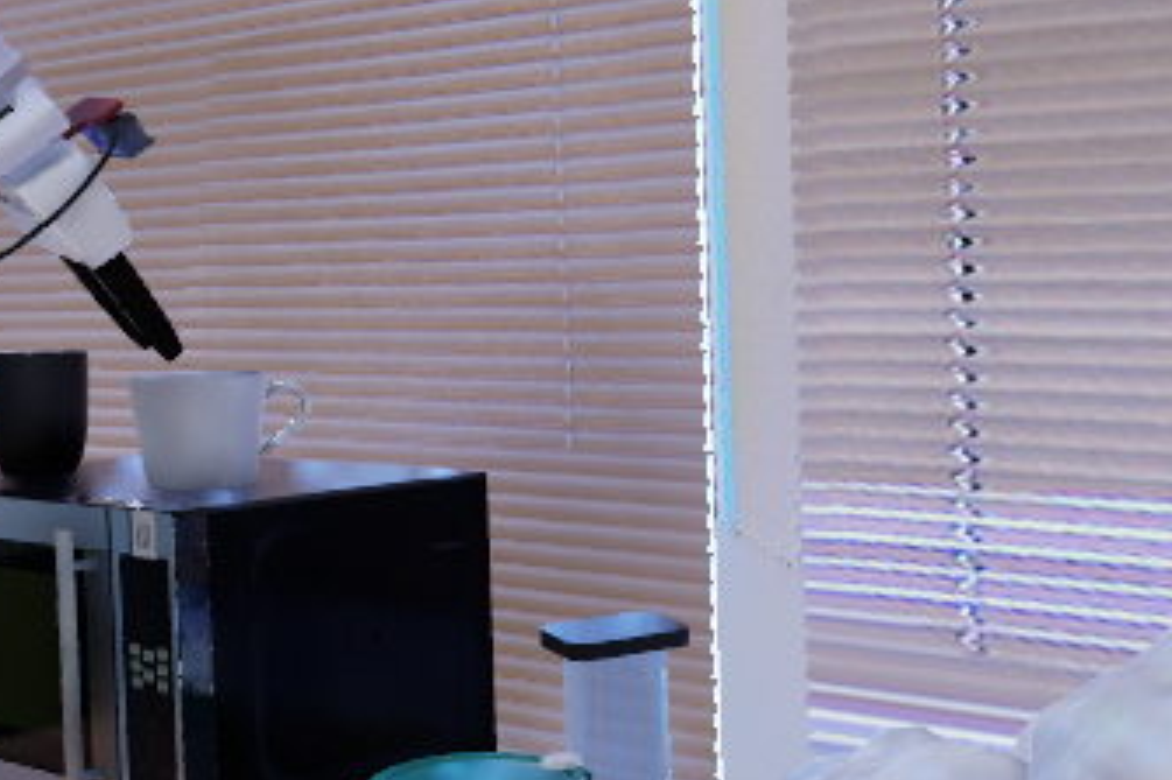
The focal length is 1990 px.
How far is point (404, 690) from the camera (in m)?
1.510
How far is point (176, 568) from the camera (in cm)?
135.1
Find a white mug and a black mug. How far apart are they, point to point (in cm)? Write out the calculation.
White mug: pixel (222, 452), depth ≈ 147.2 cm
Black mug: pixel (29, 428), depth ≈ 160.9 cm
Offset in the image plane ≈ 18.8 cm
Depth offset = 160.9 - 147.2 = 13.7 cm
Straight-line distance = √(offset in the image plane² + depth offset²) = √(18.8² + 13.7²) = 23.3 cm
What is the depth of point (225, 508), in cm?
138.1
